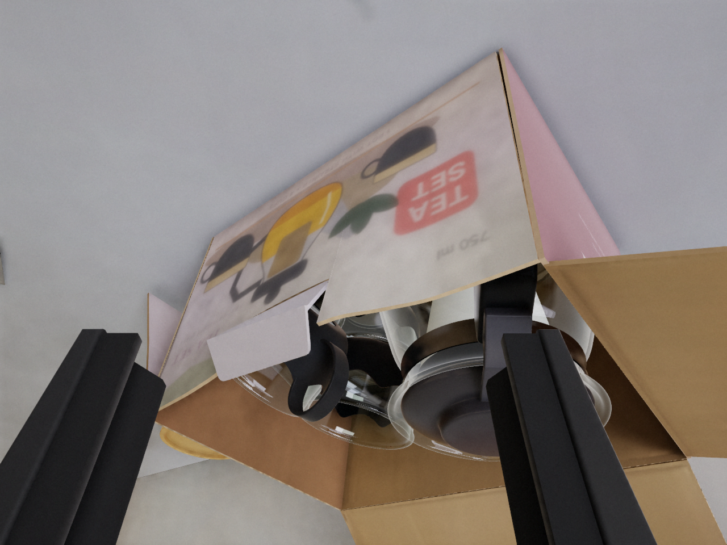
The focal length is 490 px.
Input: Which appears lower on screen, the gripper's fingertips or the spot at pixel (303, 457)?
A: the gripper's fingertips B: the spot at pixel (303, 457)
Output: B
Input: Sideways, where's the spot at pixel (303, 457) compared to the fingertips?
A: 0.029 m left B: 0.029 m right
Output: A
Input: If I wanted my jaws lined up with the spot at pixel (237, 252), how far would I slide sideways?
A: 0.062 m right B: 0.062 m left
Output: B
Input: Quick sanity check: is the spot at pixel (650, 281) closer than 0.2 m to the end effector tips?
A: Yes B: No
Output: A
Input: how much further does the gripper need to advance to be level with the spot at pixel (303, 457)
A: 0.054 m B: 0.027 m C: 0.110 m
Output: A
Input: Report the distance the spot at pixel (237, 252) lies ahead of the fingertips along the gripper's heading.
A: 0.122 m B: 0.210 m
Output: A
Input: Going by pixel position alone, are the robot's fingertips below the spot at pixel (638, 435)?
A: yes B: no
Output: B
